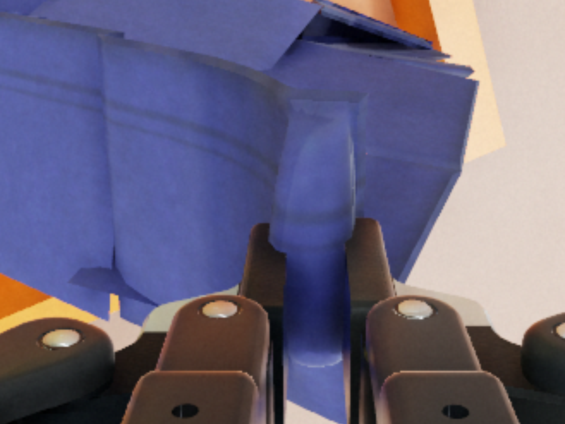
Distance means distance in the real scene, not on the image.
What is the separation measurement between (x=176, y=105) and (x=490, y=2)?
0.389 meters

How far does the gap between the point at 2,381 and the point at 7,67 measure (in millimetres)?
160

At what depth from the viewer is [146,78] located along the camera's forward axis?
0.199m

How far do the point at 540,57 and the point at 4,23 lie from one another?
39.9 cm

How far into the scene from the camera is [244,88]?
17.2cm

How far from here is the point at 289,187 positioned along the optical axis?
14.1 centimetres

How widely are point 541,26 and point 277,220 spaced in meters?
0.457

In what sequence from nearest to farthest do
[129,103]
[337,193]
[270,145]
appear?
[337,193] < [270,145] < [129,103]

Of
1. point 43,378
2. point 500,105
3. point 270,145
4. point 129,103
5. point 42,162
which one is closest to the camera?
point 43,378

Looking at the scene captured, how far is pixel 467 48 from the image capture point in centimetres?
47.1

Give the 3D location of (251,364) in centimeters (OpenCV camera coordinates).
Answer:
(-0.3, 1.7, 10.0)

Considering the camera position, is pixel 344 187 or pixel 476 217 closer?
pixel 344 187

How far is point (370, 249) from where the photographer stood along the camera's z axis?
13.9cm

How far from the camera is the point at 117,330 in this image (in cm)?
56.9

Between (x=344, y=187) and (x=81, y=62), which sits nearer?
(x=344, y=187)

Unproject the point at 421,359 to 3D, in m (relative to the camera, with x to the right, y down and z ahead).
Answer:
(0.015, 0.016, 0.100)

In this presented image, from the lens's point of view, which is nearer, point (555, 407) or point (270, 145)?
point (555, 407)

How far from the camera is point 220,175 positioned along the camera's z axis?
189mm

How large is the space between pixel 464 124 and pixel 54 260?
13.4 cm

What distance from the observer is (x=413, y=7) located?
0.486 metres

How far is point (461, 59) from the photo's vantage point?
0.472m

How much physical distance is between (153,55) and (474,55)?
309 mm

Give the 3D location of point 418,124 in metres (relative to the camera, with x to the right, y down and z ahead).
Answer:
(0.042, -0.027, 0.286)
